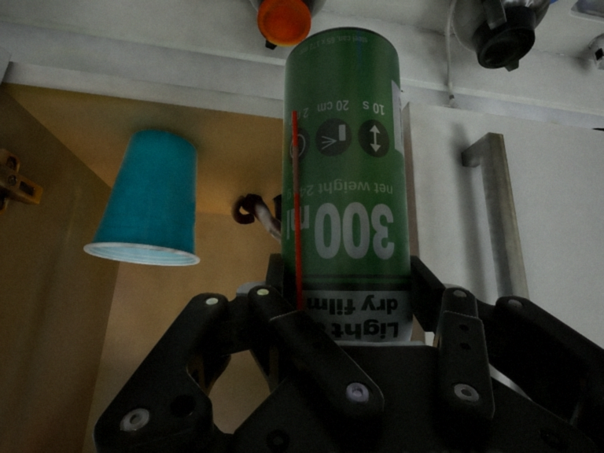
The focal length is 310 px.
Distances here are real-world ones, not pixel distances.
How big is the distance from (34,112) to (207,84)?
38.8cm

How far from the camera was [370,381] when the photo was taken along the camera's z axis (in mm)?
74

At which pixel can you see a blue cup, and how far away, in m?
(165, 201), 0.269 m

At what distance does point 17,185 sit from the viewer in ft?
0.81

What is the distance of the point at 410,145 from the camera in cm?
25.9

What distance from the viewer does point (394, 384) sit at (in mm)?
82

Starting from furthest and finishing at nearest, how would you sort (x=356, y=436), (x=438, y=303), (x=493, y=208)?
(x=493, y=208) > (x=438, y=303) > (x=356, y=436)

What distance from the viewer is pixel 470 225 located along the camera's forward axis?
247 mm

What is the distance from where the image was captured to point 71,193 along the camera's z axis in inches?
13.50

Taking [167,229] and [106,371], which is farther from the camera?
[106,371]

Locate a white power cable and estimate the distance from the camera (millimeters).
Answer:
[449,82], 679 millimeters

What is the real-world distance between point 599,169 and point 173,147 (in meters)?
0.39

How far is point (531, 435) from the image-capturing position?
0.229ft

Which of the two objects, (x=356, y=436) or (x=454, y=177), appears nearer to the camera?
(x=356, y=436)

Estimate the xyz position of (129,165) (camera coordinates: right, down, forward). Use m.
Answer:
(-0.152, -0.054, 0.274)

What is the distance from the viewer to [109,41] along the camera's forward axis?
1.976 feet

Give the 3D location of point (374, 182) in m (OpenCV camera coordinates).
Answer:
(0.032, -0.020, 0.138)

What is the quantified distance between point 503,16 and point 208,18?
54.4cm

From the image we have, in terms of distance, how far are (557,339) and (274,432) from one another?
0.303 ft
